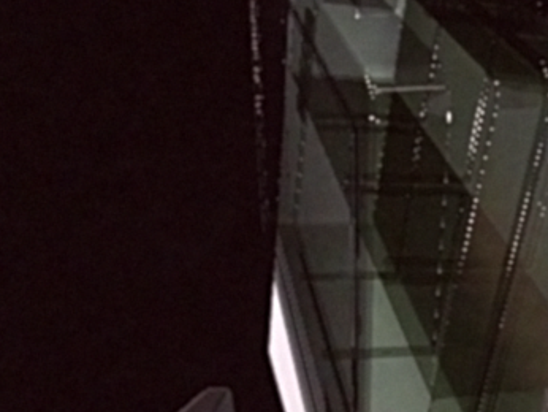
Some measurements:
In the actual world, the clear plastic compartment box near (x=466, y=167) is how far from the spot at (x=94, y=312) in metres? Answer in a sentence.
The clear plastic compartment box near (x=466, y=167) and the spot at (x=94, y=312) sit about 1.24 meters from each other.

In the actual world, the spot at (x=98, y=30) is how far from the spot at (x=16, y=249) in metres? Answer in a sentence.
The spot at (x=98, y=30) and the spot at (x=16, y=249) sit about 0.37 meters from each other.

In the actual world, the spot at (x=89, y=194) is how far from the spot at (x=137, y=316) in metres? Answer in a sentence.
The spot at (x=89, y=194) and the spot at (x=137, y=316) sit about 0.22 meters from each other.

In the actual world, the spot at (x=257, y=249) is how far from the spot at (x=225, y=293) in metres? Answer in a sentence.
The spot at (x=257, y=249) and the spot at (x=225, y=293) sit about 0.12 meters from each other.

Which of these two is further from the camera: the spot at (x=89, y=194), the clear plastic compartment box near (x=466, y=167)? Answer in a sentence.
Measured from the camera, the farther of the spot at (x=89, y=194) and the clear plastic compartment box near (x=466, y=167) is the spot at (x=89, y=194).

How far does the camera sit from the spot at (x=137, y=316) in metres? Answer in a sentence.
The spot at (x=137, y=316) lies at roughly 1.43 meters from the camera.

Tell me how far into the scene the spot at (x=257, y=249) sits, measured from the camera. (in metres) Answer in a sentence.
The distance between the camera and the spot at (x=257, y=249) comes out to 1.37 meters.

